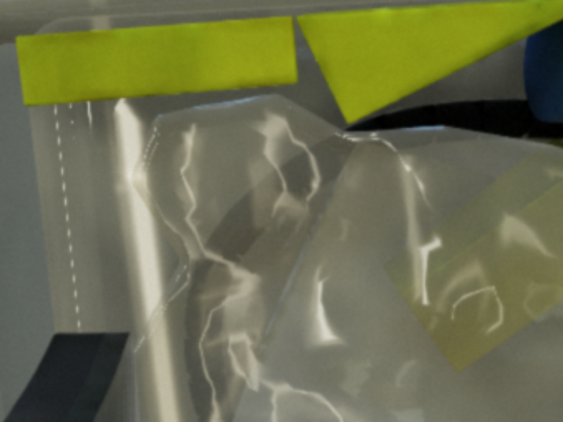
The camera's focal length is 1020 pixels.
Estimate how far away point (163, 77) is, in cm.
21.5
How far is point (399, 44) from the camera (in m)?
0.220
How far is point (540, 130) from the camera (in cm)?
26.0
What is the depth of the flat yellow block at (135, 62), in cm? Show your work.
Actual size ≈ 5.8 cm
Opposite edges: (20, 71), (295, 51)
Apparent size = √((295 − 20)² + (71 − 51)²) = 276 px
Depth = focal length × actual size / apparent size = 1020 × 5.8 / 276 = 21.4 cm
